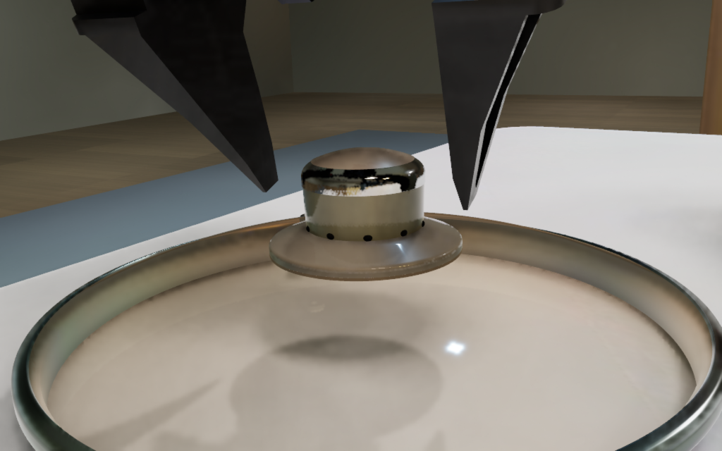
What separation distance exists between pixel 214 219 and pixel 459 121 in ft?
0.934

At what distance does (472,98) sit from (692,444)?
0.337 feet

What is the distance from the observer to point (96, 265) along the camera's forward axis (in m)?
0.363

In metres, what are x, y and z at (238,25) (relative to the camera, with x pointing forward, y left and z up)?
(0.243, 0.043, 0.071)

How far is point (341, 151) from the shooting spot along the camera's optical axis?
9.49 inches

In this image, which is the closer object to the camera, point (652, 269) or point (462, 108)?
point (462, 108)

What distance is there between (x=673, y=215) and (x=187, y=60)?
1.041 ft

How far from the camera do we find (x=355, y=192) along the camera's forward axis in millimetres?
223

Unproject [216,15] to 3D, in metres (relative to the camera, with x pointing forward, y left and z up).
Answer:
(0.234, 0.049, 0.071)

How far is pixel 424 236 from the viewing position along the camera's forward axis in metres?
0.235

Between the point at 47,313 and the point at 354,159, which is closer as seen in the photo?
the point at 354,159

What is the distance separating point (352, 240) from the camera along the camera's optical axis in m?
0.228

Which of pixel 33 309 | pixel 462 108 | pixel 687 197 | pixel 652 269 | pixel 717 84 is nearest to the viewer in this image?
pixel 462 108

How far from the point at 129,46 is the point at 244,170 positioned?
59 mm

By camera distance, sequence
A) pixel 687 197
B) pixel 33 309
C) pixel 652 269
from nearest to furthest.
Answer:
pixel 652 269, pixel 33 309, pixel 687 197

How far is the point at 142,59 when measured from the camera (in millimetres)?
214

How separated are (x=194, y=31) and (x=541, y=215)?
0.268 meters

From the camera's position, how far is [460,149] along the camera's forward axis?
0.651 feet

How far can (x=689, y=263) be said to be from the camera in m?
0.333

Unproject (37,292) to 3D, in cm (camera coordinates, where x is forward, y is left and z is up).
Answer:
(32.7, 15.4, -3.2)

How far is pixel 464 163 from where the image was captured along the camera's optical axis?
0.666 ft

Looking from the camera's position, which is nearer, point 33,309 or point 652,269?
point 652,269
